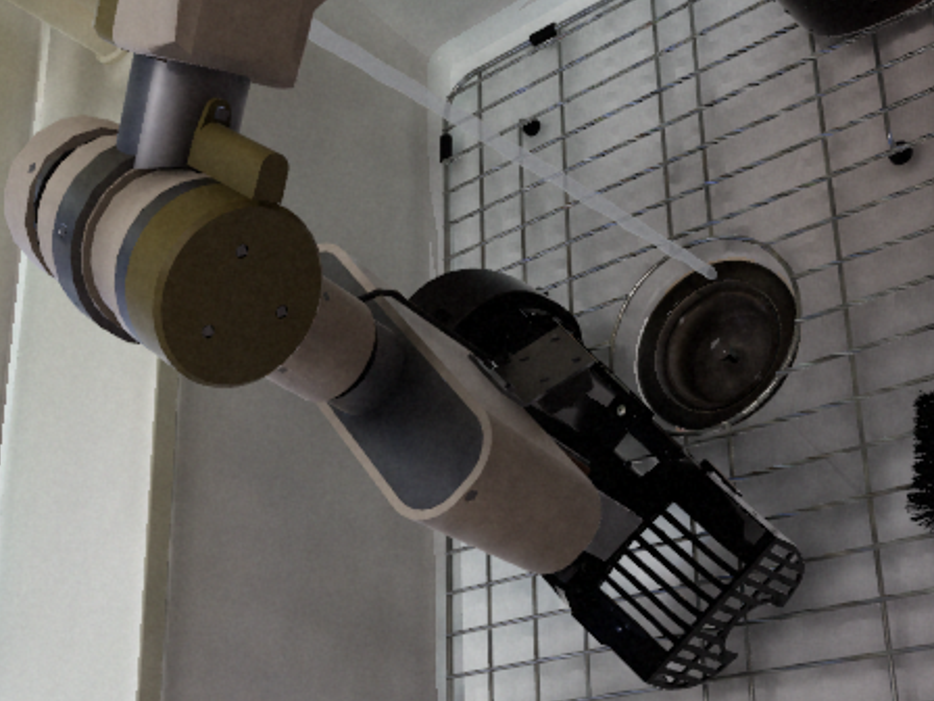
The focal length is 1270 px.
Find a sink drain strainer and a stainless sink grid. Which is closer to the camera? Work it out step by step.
Sink drain strainer: at (730, 343), depth ≈ 79.2 cm
Stainless sink grid: at (897, 153), depth ≈ 69.8 cm
Comparison: 69.8 < 79.2
Answer: stainless sink grid
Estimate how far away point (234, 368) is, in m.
0.337
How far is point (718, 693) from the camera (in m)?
0.701
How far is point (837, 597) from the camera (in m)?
0.670
